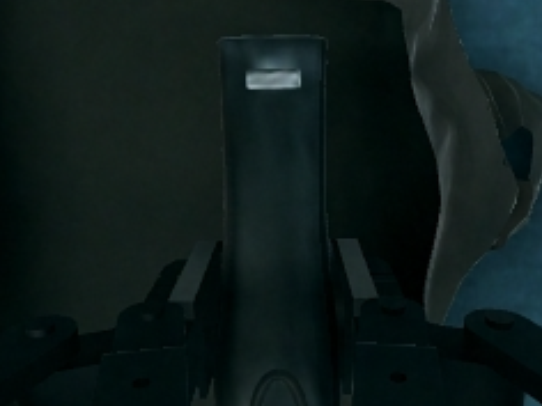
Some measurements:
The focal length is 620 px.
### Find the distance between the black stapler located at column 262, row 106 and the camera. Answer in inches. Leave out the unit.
5.4

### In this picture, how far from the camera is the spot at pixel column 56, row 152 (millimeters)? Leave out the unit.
238

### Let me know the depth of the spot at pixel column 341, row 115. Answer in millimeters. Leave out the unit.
227

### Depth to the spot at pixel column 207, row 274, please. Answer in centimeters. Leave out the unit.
13.4

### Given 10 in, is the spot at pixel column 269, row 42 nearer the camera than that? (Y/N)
Y

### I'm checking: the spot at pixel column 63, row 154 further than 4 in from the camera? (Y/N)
Y

